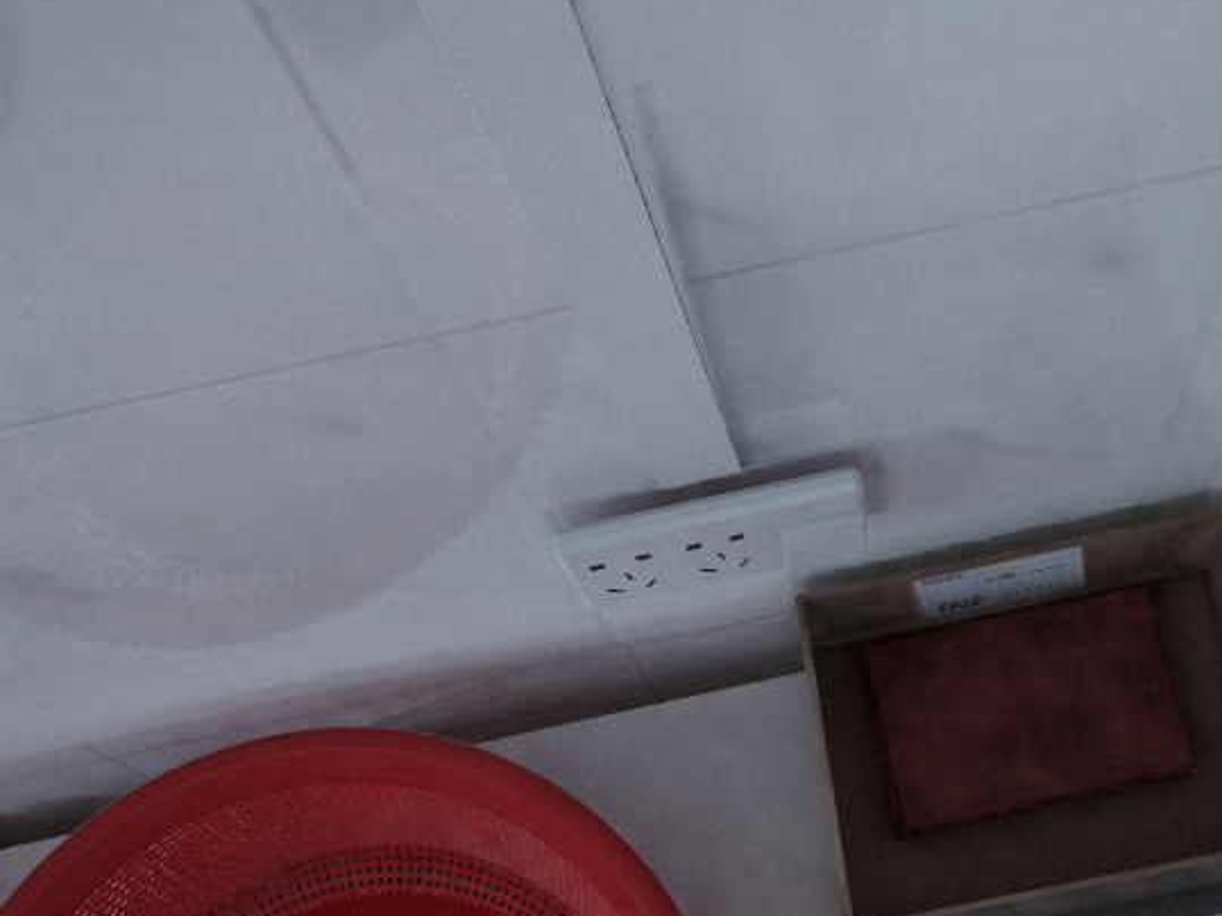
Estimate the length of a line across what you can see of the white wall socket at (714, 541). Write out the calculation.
Physical size ≈ 11.7 cm
Edge pixels: (567, 573), (865, 509)
Size in pixels = √((865 − 567)² + (573 − 509)²) = 305 px
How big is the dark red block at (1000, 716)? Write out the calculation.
Physical size ≈ 14.4 cm
Edge pixels: (875, 744), (1171, 678)
Size in pixels = √((1171 − 875)² + (744 − 678)²) = 303 px
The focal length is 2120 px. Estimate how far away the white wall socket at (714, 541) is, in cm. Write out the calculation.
Distance from the camera = focal length × physical size ÷ size in pixels = 2120 × 11.7 ÷ 305 = 81.3 cm
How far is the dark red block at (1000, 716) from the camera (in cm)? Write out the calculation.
Distance from the camera = focal length × physical size ÷ size in pixels = 2120 × 14.4 ÷ 303 = 100.8 cm
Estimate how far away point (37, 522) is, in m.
0.69
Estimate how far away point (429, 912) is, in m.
1.00
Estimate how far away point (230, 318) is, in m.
0.58
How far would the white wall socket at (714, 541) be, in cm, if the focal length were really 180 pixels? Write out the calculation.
Distance from the camera = focal length × physical size ÷ size in pixels = 180 × 11.7 ÷ 305 = 6.9 cm
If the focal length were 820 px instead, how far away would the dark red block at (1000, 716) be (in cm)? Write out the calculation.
Distance from the camera = focal length × physical size ÷ size in pixels = 820 × 14.4 ÷ 303 = 39.0 cm
